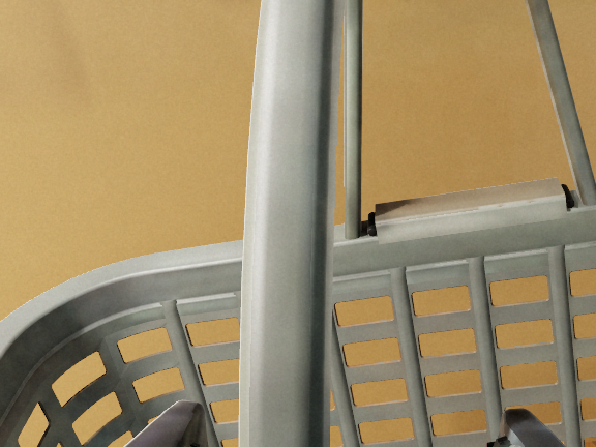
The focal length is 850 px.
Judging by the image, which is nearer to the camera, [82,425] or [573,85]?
[573,85]

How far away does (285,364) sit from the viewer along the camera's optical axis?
7.4 centimetres

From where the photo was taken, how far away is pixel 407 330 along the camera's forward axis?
1.308 feet

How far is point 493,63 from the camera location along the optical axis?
50.4 centimetres

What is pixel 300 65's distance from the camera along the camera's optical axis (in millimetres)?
81

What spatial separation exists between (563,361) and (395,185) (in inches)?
7.05

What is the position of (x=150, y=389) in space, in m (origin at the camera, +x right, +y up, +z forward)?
(-0.106, -0.120, 0.615)

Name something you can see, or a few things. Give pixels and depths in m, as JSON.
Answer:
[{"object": "gray plastic basket", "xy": [535, 236], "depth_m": 0.377}]

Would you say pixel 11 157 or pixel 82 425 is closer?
pixel 11 157

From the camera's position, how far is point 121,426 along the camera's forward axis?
41.5 cm

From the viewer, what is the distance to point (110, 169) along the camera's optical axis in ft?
1.78

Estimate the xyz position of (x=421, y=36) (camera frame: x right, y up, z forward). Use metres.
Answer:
(0.073, 0.110, 0.499)

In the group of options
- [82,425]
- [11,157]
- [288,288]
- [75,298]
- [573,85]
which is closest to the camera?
[288,288]

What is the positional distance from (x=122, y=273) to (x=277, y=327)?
339 millimetres

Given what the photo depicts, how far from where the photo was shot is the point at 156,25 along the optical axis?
503 millimetres

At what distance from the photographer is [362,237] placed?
0.39 metres

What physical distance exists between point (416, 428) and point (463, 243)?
0.10 meters

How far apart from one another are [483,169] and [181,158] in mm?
190
